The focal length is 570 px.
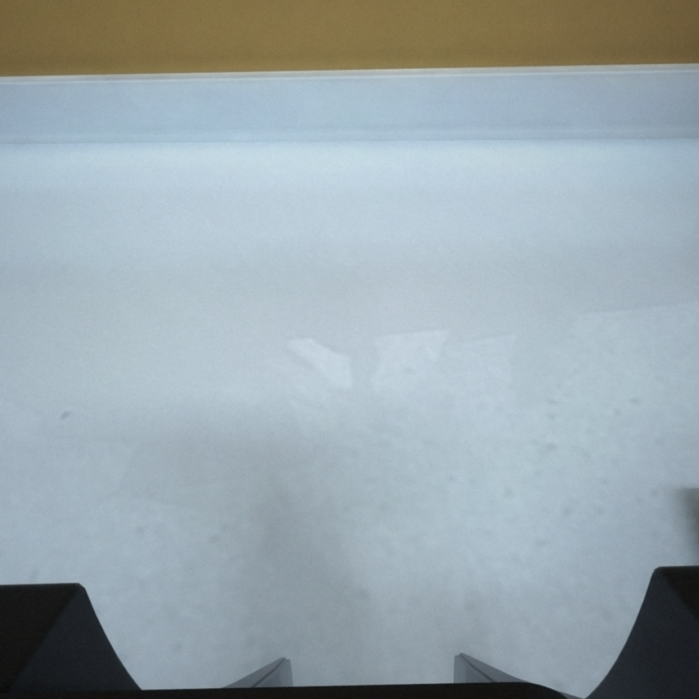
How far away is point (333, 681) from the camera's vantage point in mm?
200

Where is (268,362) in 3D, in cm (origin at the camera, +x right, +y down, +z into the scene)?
(-4.4, 0.7, 30.7)

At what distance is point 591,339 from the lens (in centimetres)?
31.0

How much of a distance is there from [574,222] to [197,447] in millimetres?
286

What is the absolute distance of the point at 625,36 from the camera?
0.43 meters

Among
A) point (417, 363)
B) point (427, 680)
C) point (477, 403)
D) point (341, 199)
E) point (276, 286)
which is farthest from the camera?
point (341, 199)

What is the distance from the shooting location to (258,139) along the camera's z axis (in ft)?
1.60

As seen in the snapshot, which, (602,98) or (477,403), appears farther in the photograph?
(602,98)

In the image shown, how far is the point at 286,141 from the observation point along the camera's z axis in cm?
48.5

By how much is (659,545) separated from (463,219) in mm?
240

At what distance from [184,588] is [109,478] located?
0.07m

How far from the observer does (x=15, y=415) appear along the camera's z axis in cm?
28.8

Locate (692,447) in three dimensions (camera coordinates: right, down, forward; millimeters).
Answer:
(156, 45, 261)

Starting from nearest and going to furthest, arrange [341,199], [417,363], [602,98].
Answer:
[417,363] → [341,199] → [602,98]

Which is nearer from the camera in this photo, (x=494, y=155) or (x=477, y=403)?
(x=477, y=403)

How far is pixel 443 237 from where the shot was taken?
380 mm

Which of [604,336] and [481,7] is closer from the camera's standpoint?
[604,336]

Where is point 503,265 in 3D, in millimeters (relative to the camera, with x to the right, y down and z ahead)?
(97, -53, 358)

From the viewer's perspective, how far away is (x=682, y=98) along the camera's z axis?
0.45 metres

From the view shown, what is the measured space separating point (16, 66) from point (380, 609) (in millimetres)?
515

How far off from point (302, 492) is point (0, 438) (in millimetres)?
153

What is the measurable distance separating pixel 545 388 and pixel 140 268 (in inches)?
10.15

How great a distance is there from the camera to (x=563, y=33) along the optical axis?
1.429 ft
